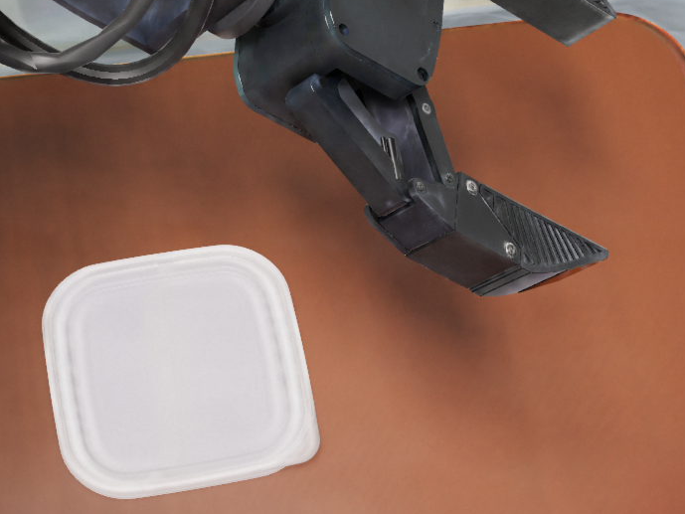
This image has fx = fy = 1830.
estimated depth of pixel (355, 70) (centimetres): 60.7
depth to the plastic container lid at (201, 394) (centimetres): 83.4
pixel (309, 334) z distance from camera (centimetres): 85.5
pixel (355, 70)–the plastic container lid at (201, 394) distance (centimetres): 26.8
pixel (343, 192) distance to camera (centimetres): 89.2
measured distance pixel (343, 192) to pixel (119, 190) (centimetres): 10.8
pixel (212, 84) → pixel (309, 334) length (centimetres): 14.7
pixel (119, 190) z distance from camera (centimetres): 88.5
